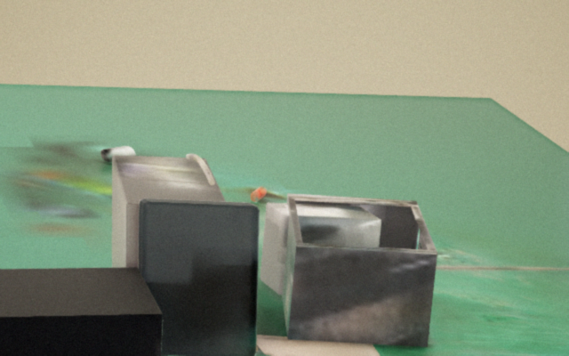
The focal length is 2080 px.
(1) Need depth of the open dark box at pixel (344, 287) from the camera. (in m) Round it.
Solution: The camera is separated from the open dark box at pixel (344, 287) by 3.6 m.
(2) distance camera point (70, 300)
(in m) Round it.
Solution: Point (70, 300) lies at roughly 3.2 m from the camera.
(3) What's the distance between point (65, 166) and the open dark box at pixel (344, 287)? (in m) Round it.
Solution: A string stretched from point (65, 166) to the open dark box at pixel (344, 287) would measure 1.3 m.
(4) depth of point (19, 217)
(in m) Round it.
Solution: As far as I can tell, point (19, 217) is 4.2 m from the camera.
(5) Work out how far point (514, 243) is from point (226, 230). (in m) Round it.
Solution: The Euclidean distance from point (514, 243) to point (226, 230) measures 1.1 m.
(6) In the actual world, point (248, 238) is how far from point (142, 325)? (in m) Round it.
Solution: The vector from point (248, 238) to point (142, 325) has a length of 0.3 m.
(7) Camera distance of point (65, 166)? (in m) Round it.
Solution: The distance between the camera and point (65, 166) comes out to 4.7 m.
